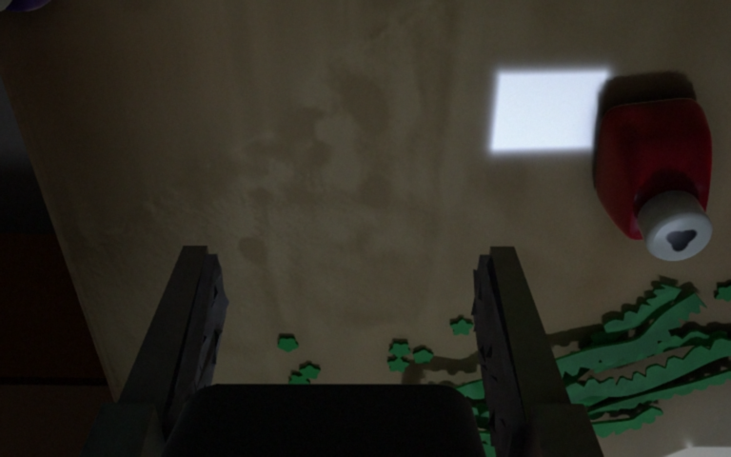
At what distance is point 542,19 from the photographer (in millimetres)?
176

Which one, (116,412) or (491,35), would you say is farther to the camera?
(491,35)

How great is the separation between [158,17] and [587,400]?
7.29 inches

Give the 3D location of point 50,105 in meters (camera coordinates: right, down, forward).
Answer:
(-0.081, -0.032, 0.191)

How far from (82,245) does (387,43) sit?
10.9 cm

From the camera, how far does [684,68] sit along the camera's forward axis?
184 millimetres

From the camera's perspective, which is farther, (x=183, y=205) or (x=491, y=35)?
(x=183, y=205)

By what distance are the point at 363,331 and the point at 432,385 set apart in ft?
0.599

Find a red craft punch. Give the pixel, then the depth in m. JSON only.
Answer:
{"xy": [664, 184], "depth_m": 0.179}

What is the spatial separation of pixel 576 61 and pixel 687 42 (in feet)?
0.087

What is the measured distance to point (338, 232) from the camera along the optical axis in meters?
0.216

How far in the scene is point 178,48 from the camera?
18.1 centimetres

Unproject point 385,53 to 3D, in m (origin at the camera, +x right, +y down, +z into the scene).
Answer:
(0.005, -0.043, 0.182)

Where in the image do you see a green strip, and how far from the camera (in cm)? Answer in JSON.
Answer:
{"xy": [578, 361], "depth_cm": 23.9}

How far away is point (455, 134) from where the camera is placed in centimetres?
19.6

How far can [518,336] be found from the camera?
118mm

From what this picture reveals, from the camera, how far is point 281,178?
20.5 cm

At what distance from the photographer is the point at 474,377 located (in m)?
0.256

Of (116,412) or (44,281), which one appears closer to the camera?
(116,412)
